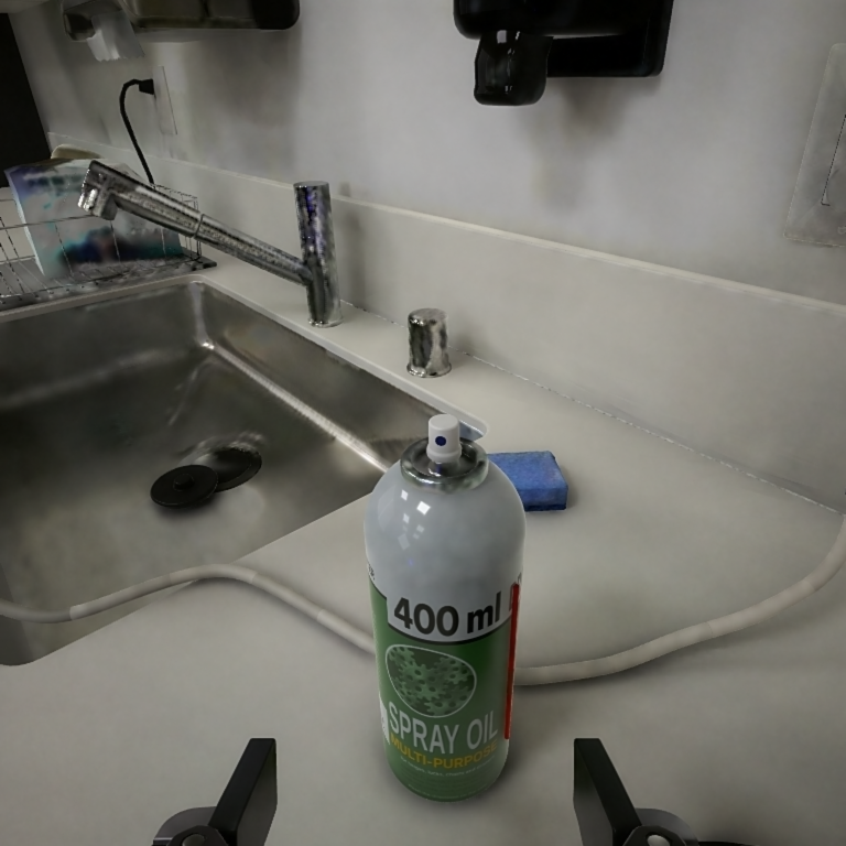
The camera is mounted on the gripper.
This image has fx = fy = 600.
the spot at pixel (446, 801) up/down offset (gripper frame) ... down 0.082 meters
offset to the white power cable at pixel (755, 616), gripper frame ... right 0.183 meters, down 0.015 meters, forward 0.146 meters
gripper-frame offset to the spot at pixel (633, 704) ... right 0.113 meters, down 0.060 meters, forward 0.136 meters
